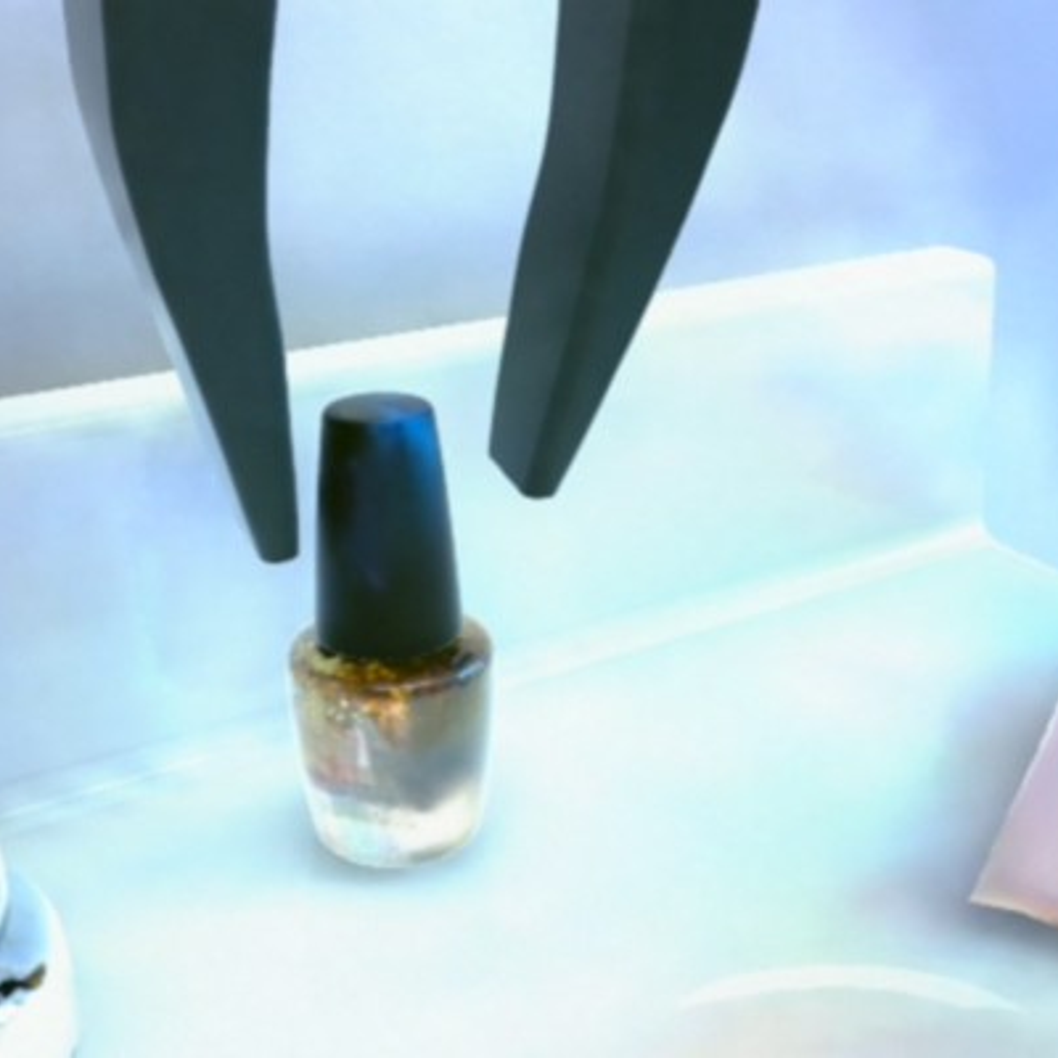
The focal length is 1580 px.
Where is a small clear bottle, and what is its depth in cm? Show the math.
Location: (432, 736)
Opposite edges: (296, 746), (494, 736)
Apparent size = √((494 - 296)² + (746 - 736)²) = 198 px
Physical size ≈ 3.0 cm
Depth = focal length × physical size / apparent size = 1580 × 3.0 / 198 = 23.9 cm
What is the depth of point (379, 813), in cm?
23.8
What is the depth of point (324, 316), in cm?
28.7
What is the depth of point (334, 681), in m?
0.232
